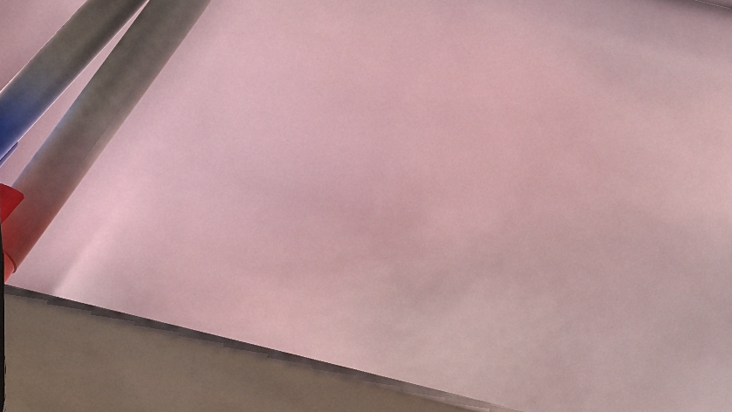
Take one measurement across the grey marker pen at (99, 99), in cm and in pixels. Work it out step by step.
Real span: about 1.2 cm
Opposite edges: (83, 88), (126, 119)
Span in the image = sqrt((126 - 83)^2 + (119 - 88)^2) = 53 px
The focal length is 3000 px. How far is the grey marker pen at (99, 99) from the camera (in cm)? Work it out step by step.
Depth = focal length * real span / span in the image = 3000 * 1.2 / 53 = 67.9 cm
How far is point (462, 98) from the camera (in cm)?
68.6
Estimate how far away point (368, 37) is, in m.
0.69
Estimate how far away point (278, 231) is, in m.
0.66
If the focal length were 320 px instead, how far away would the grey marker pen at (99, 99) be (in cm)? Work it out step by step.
Depth = focal length * real span / span in the image = 320 * 1.2 / 53 = 7.2 cm
